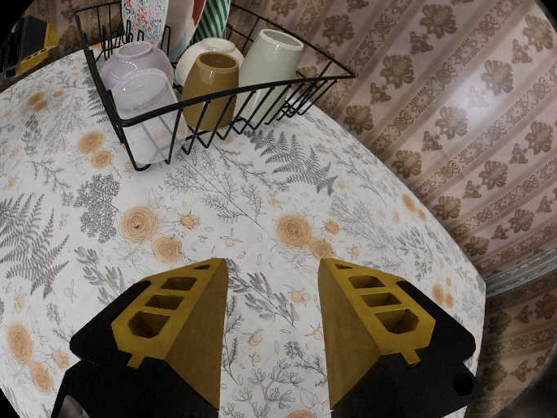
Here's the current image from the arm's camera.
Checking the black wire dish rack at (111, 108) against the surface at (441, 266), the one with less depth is the black wire dish rack at (111, 108).
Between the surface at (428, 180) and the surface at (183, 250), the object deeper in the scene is the surface at (428, 180).
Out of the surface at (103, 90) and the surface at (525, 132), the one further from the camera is the surface at (525, 132).
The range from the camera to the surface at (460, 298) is 0.327 metres.
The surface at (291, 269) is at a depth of 0.241 metres.
